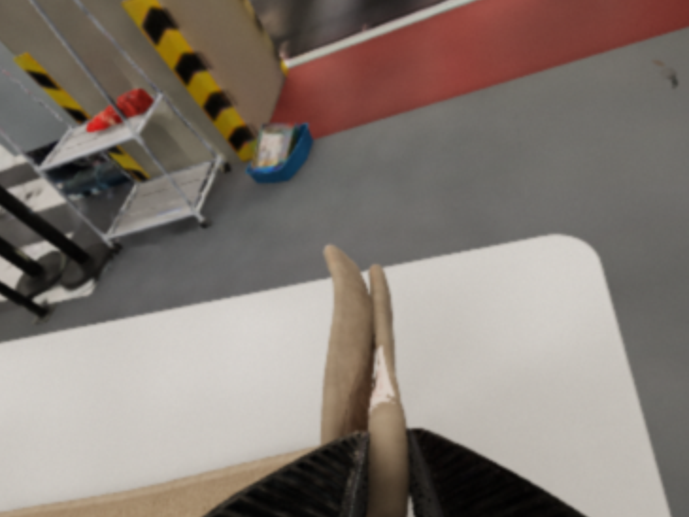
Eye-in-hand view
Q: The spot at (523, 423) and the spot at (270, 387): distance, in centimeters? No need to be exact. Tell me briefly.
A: A string stretched from the spot at (523, 423) to the spot at (270, 387) would measure 22cm.
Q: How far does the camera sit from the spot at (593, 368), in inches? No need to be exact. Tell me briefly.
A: Relative to the camera, the spot at (593, 368) sits at a depth of 13in.
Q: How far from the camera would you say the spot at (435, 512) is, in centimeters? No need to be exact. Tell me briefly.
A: The spot at (435, 512) appears at a camera distance of 9cm.
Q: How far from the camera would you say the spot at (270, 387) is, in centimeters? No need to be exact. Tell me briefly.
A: From where the picture was taken, the spot at (270, 387) is about 44cm away.
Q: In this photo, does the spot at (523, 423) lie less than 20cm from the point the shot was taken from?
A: no
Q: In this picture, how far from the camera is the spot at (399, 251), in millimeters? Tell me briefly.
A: The spot at (399, 251) sits 1590mm from the camera.
